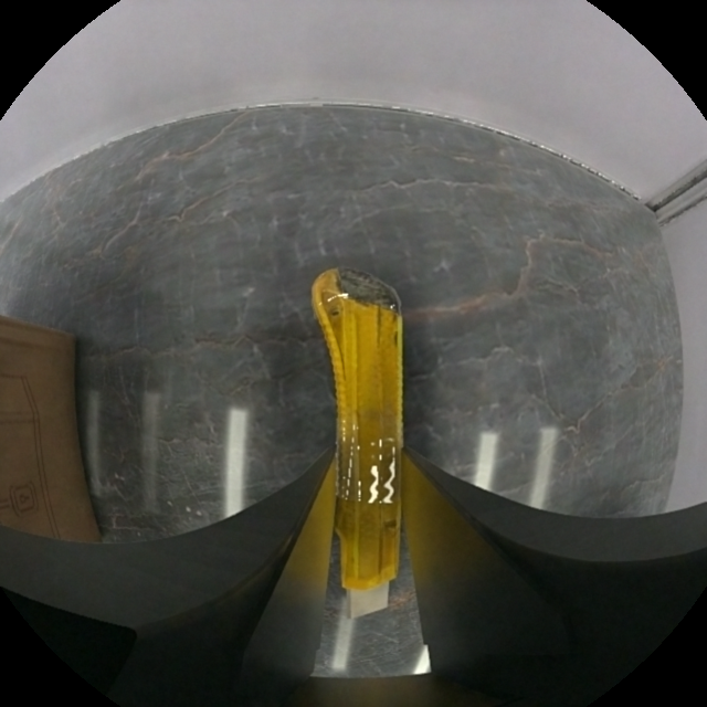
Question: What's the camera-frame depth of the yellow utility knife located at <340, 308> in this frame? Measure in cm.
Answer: 10 centimeters

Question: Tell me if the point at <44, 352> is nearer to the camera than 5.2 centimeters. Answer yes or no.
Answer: no

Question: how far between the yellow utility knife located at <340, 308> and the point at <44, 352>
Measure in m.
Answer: 0.20 meters

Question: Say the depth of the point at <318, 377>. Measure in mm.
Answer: 144 millimeters

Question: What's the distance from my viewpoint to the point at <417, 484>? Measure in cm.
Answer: 7 centimeters

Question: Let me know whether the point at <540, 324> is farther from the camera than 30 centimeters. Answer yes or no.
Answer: no

